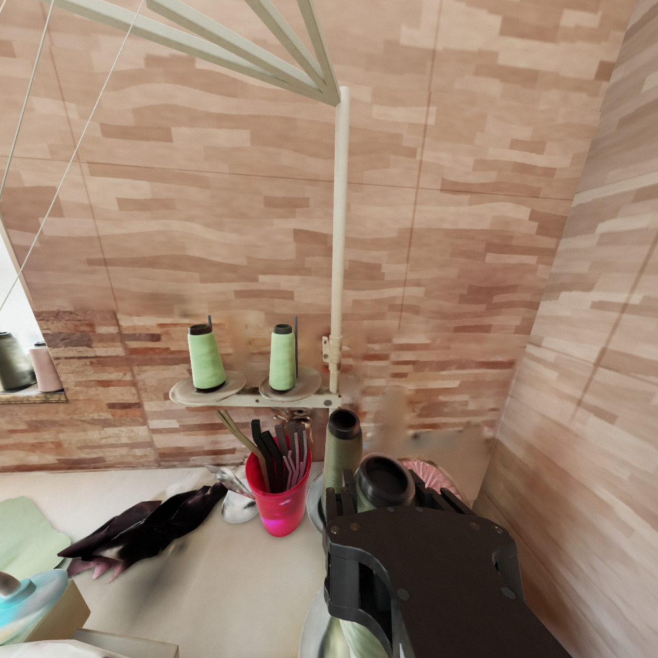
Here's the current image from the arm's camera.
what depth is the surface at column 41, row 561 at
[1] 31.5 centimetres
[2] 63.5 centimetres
[1] 31.5 centimetres
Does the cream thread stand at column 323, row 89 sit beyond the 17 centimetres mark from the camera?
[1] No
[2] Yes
[2] Yes
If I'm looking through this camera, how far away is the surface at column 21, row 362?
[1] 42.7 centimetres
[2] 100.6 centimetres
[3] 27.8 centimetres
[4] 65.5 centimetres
[1] 42.7 centimetres
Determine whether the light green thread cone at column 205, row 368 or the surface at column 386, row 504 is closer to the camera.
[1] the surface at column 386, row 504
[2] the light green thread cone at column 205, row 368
[1] the surface at column 386, row 504
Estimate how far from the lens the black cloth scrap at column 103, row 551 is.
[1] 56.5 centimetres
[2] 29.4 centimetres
[2] 29.4 centimetres
